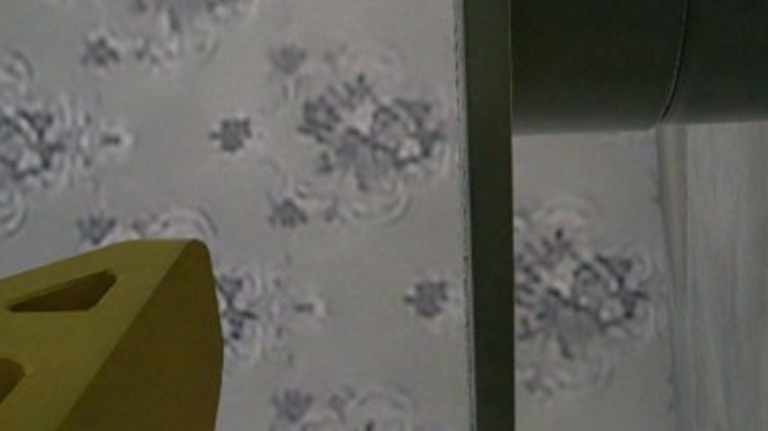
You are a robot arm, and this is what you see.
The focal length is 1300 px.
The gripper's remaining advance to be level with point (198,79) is 29.0 centimetres.
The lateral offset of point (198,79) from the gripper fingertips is 10.2 centimetres left.
